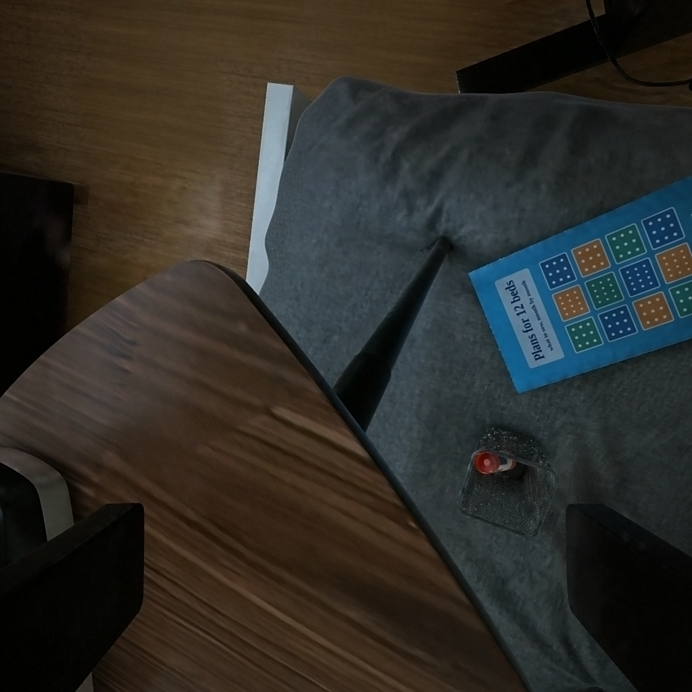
Estimate how far from the lens the spot at pixel 82,151 is.
129.6 cm
How far away does the grey mesh bin seen at 519,473 sit from the point where this was shot?
62.8 cm
How far does the spot at pixel 217,181 lie from the point of view of this shot?
119.6 cm
Of the spot at pixel 263,203 and the spot at pixel 334,609, which is a longer way from the camera?
the spot at pixel 263,203
At what distance from the camera does the spot at pixel 633,507 appear?
61.2 cm
